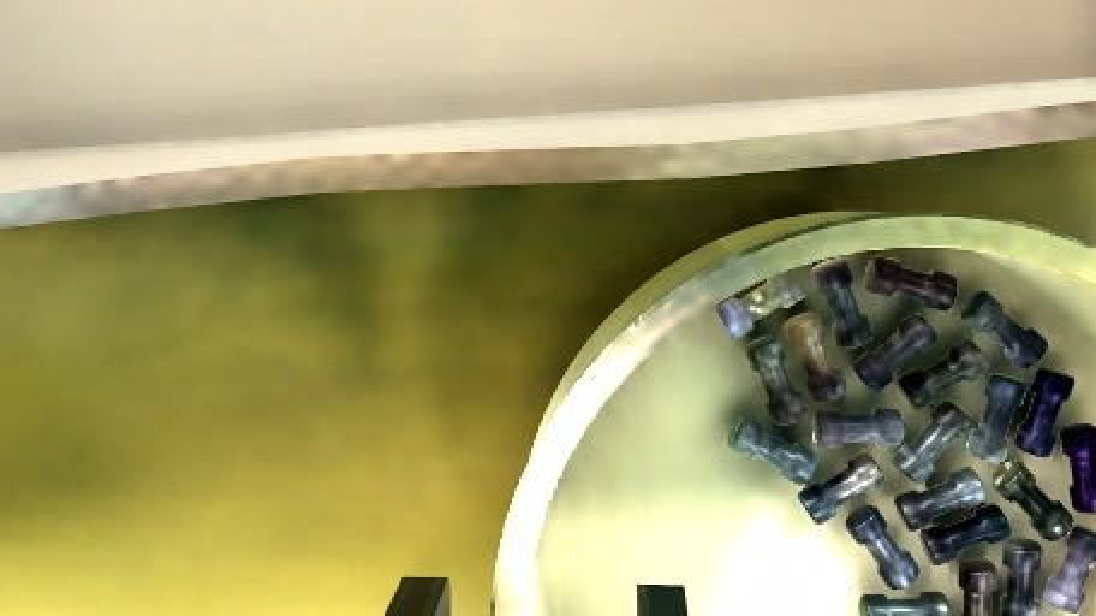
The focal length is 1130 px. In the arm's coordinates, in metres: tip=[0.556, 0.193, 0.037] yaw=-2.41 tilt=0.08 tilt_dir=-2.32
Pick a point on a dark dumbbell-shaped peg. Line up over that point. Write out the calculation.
Dark dumbbell-shaped peg: pixel (1053, 528)
Spot straight below the gripper: (542, 526)
Offset right in the image ≈ 0.092 m
Offset up in the image ≈ 0.001 m
Image right, in the arm's axes = (cos(yaw), sin(yaw)) = (cos(-2.41), sin(-2.41)) = (-0.744, -0.668)
Image up, in the arm's axes = (-sin(yaw), cos(yaw)) = (0.668, -0.744)
Move = offset right * image right + offset up * image up = 0.092 * (-0.744, -0.668) + 0.001 * (0.668, -0.744) = (-0.068, -0.062) m
New position = tip + move = (0.556, 0.193) + (-0.068, -0.062) = (0.488, 0.131) m
Distance to move = sqrt((-0.068)^2 + (-0.062)^2) = 0.092 m
Already lined up (within 0.02 m)? 0.092 >= 0.02, so no
